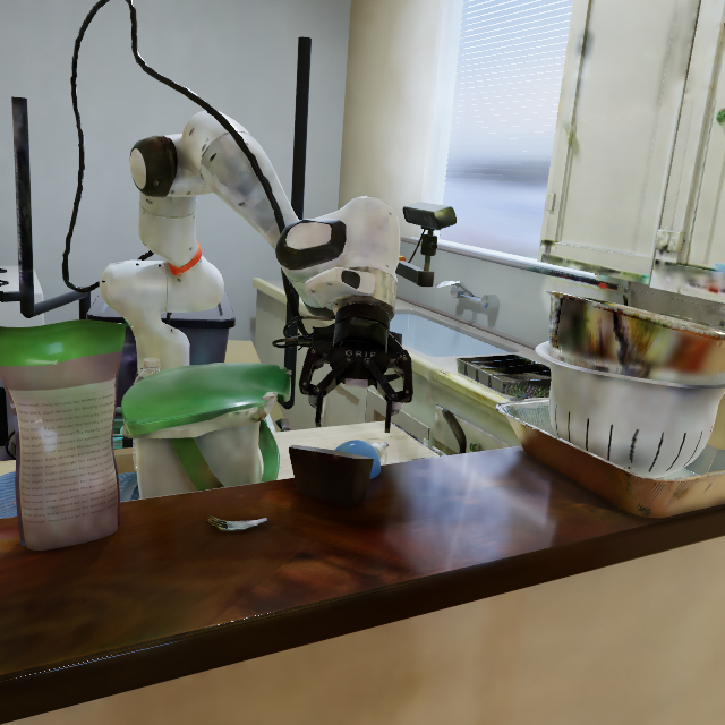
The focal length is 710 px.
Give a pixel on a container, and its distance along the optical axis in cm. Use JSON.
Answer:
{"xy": [178, 432], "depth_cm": 87.5}

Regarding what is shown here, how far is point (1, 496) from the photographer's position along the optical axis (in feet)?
3.27

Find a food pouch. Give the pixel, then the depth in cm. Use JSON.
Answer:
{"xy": [82, 480], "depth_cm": 68.5}

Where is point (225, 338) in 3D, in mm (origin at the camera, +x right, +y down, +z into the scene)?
(-351, -63, 1815)

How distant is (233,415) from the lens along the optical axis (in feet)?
2.94

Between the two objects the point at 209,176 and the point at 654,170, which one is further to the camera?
the point at 654,170

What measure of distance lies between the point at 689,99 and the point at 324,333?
3.419 feet

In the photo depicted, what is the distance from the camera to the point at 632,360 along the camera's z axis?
82.0 cm

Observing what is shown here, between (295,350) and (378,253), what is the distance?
3.313ft

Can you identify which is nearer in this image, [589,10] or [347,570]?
[347,570]

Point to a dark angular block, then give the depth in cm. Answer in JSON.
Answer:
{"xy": [343, 474], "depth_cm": 80.7}

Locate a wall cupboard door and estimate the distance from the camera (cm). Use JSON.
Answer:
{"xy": [641, 95], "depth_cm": 163.9}

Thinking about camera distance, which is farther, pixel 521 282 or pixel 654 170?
pixel 521 282

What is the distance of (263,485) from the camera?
856 mm

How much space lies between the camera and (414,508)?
2.704 ft

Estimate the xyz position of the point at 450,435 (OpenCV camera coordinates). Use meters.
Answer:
(0.259, 0.216, 2.083)

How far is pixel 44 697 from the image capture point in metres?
0.53

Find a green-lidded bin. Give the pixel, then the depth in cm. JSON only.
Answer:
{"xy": [210, 389], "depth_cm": 94.3}

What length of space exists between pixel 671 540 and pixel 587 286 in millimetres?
1539

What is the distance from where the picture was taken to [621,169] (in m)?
1.70

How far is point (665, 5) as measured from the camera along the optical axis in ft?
5.15

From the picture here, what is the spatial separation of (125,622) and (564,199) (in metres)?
1.62
